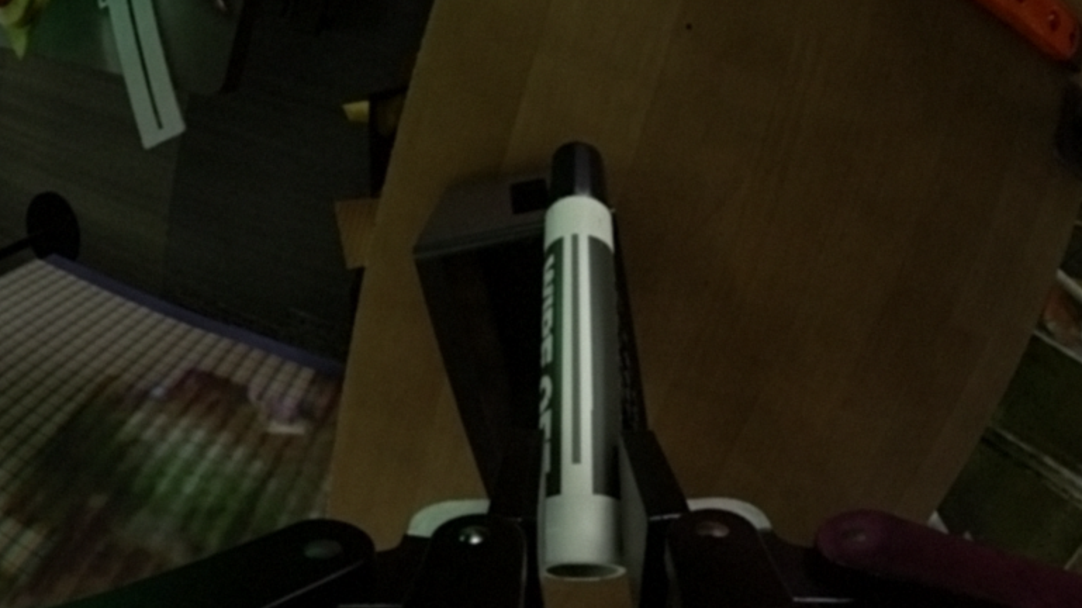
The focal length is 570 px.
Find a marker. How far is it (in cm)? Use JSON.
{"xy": [587, 513], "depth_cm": 9.6}
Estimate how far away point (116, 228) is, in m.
1.143
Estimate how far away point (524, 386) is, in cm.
35.4
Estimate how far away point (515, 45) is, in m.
0.322
